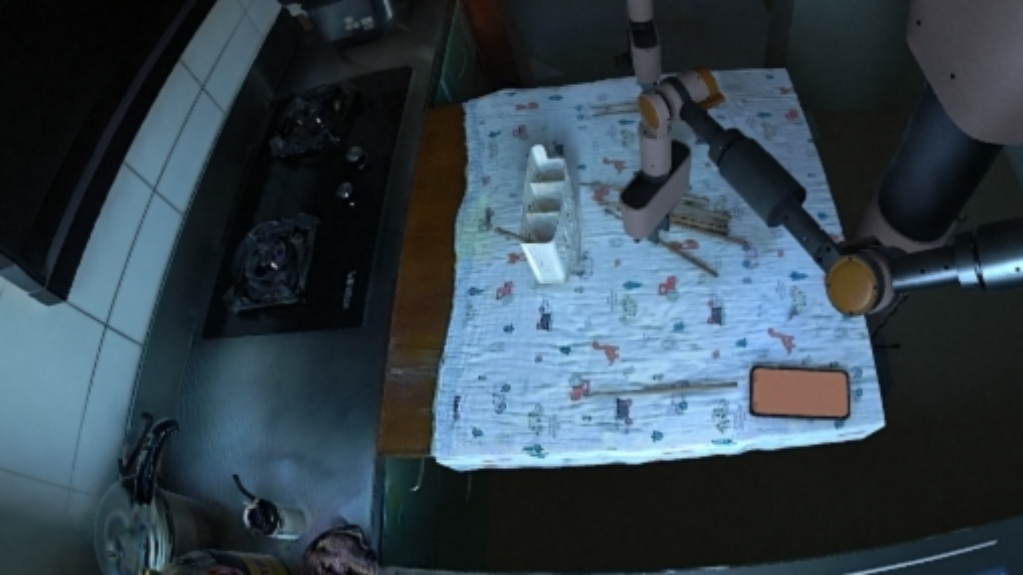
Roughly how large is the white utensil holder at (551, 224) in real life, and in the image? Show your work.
True span ~ 22.4 cm
Opposite edges: (547, 156), (547, 284)
Span in pixels = 284 - 156 = 128 px
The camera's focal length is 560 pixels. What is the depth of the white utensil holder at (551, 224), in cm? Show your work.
Depth = focal length * true span / span in pixels = 560 * 22.4 / 128 = 98.0 cm
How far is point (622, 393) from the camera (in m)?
0.84
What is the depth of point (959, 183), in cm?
67.3
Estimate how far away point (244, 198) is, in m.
1.24
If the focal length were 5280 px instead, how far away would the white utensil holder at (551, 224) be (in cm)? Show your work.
Depth = focal length * true span / span in pixels = 5280 * 22.4 / 128 = 924.0 cm
